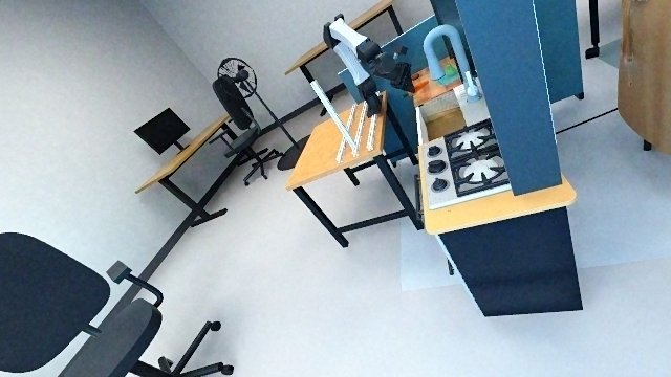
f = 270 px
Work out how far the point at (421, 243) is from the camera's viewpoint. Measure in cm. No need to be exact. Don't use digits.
one hundred twenty-eight centimetres

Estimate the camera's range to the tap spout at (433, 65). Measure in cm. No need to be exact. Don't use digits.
eighty-nine centimetres

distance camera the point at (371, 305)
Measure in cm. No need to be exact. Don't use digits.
one hundred nineteen centimetres

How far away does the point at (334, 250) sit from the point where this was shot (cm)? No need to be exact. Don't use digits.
one hundred fifty-eight centimetres

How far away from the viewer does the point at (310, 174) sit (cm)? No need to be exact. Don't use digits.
one hundred twenty-four centimetres

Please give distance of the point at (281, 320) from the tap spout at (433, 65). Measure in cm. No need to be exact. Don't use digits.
one hundred thirty-seven centimetres

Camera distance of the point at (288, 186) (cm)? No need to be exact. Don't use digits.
one hundred twenty-nine centimetres

